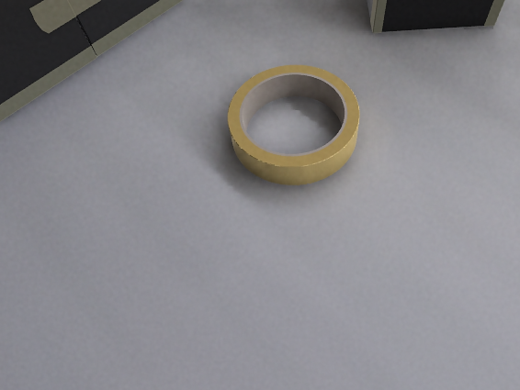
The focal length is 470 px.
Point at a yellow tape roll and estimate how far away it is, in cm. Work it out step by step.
Pixel: (322, 81)
Edges: (227, 125), (358, 125)
Apparent size = 358 - 227 = 131 px
Actual size ≈ 9.5 cm
Distance from the camera = focal length × actual size / apparent size = 470 × 9.5 / 131 = 34.1 cm
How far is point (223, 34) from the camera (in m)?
0.426
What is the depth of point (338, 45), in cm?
41.4
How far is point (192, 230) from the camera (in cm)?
33.2
